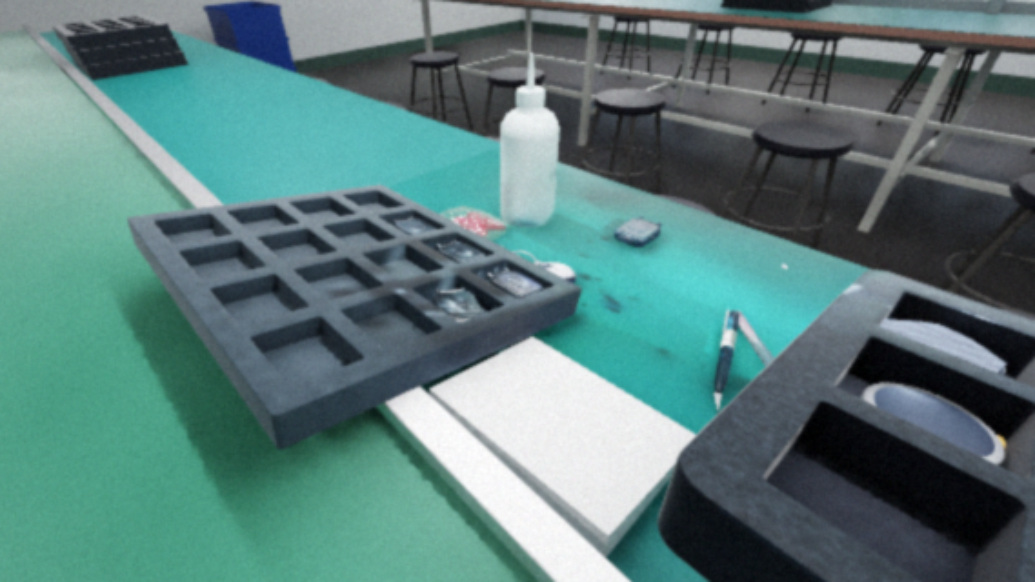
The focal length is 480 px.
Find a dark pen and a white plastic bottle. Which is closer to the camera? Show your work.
Dark pen: pixel (721, 368), depth ≈ 40.1 cm
White plastic bottle: pixel (535, 170), depth ≈ 57.5 cm
Depths: 40.1 < 57.5
Answer: dark pen
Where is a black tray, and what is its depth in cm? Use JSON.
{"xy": [341, 333], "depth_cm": 35.4}
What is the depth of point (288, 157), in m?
0.859
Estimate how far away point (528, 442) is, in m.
0.323
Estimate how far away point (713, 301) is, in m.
0.489
